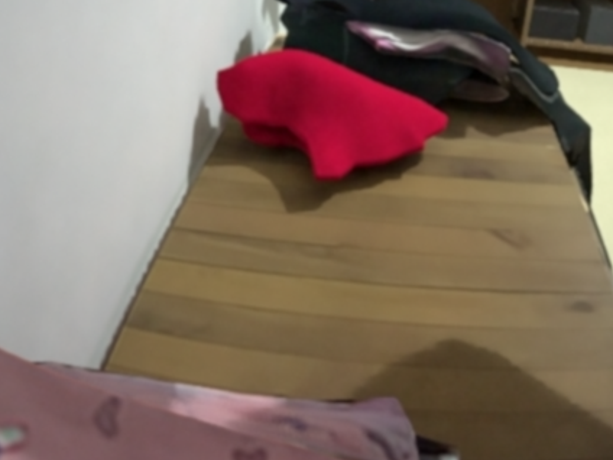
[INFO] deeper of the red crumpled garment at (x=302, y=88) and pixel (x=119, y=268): red crumpled garment at (x=302, y=88)
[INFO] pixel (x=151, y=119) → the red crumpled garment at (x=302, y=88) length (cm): 19.5
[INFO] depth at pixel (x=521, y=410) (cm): 42.0
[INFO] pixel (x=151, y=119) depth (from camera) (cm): 56.2
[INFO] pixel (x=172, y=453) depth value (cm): 16.1
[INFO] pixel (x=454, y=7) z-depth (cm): 73.7
